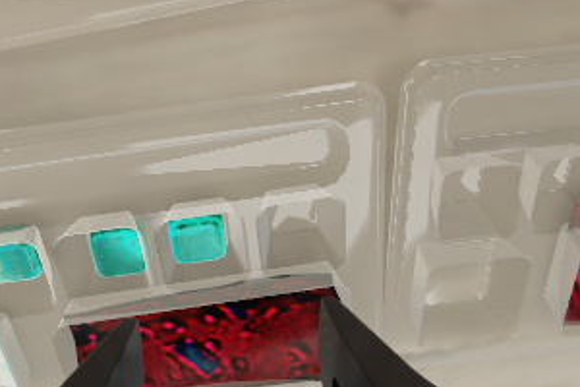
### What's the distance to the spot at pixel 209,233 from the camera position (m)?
About 0.158 metres

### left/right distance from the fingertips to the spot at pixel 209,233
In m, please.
Left by 0.005 metres

